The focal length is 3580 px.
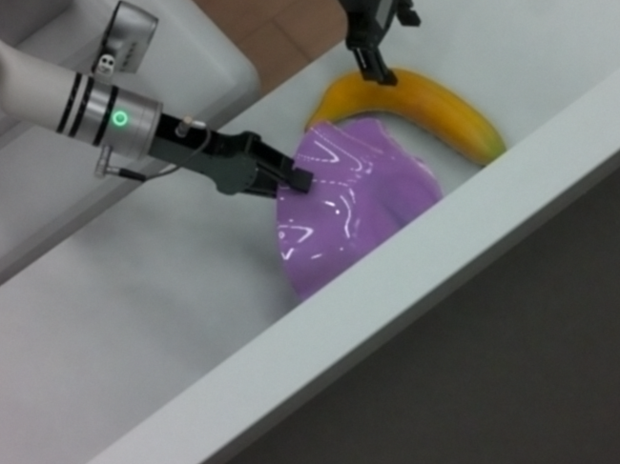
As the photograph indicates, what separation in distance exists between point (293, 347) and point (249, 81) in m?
1.81

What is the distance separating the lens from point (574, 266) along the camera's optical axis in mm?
2323

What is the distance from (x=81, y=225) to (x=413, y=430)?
5.150 ft

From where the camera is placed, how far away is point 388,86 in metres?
3.40

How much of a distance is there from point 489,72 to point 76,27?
2.078 feet

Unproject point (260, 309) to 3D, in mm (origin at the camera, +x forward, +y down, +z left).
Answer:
(3336, 72, 46)

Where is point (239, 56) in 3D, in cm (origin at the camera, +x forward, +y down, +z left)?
(395.4, -19.4, 7.7)

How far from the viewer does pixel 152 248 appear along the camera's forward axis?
3.37 m

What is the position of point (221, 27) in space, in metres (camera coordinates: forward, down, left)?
(4.323, -0.248, 0.107)

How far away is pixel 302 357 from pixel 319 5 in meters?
2.22

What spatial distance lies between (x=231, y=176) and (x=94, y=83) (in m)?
0.15

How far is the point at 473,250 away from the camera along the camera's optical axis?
2.17 meters

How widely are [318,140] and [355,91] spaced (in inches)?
6.40

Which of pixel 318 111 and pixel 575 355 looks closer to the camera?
pixel 575 355

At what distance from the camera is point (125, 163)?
3.89 m

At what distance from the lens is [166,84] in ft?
12.87

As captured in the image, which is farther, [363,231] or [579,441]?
[363,231]

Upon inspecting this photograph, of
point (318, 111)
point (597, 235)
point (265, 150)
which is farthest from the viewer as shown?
point (318, 111)

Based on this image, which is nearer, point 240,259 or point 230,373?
point 230,373

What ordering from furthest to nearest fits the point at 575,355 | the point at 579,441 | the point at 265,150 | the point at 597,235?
the point at 265,150
the point at 579,441
the point at 575,355
the point at 597,235

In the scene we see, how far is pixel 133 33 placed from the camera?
10.505 feet

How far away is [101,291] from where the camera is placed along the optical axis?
334.5cm

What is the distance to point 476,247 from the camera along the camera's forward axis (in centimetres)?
217.4
